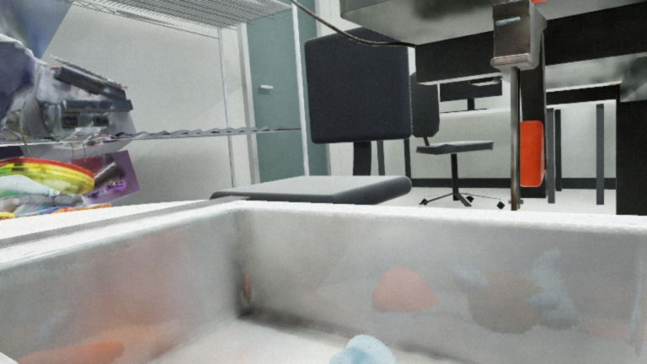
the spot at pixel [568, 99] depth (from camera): 123 cm
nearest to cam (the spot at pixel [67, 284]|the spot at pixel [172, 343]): the spot at pixel [67, 284]
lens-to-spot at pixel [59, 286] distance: 18 cm
